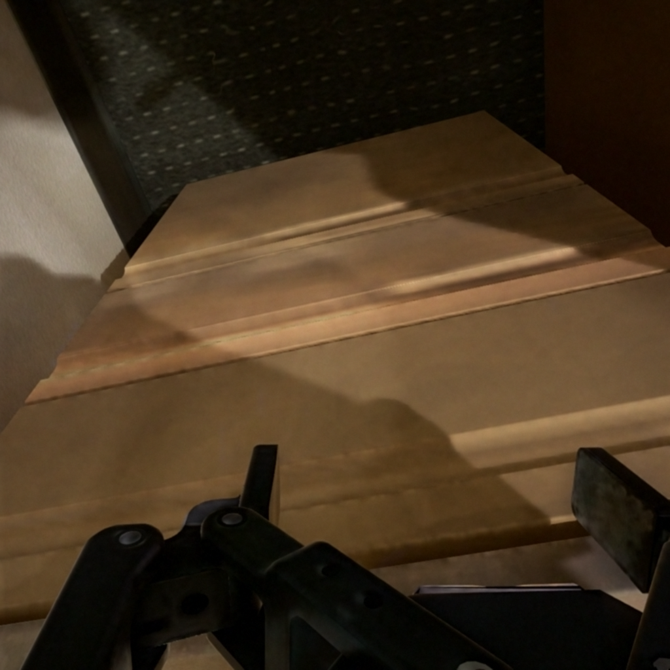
Which is nearer to us in this shot, the spot at (161,550) or the spot at (415,158)? -> the spot at (161,550)
Guess how far the spot at (653,339) is from the lens. (Unit: centimetres) A rough figure will do. -> 23 cm
Give an estimate of the distance between the spot at (146,41) and the spot at (380,247). (Unit: centimetres) A rough figure will do. -> 51 cm
How far does the spot at (380,247) lie from the point of view of this shot? (Unit: centimetres) A rough figure will do. -> 38 cm
Which of the spot at (146,41) or the spot at (633,179) is the shorter distance from the camera? -> the spot at (633,179)
Give me the range from the camera to the spot at (303,248). (Unit: centimetres) A rough figure will do. -> 42 cm
The spot at (633,179) to the spot at (303,248), how far? (Unit: centimetres) A rough figure will do. -> 31 cm
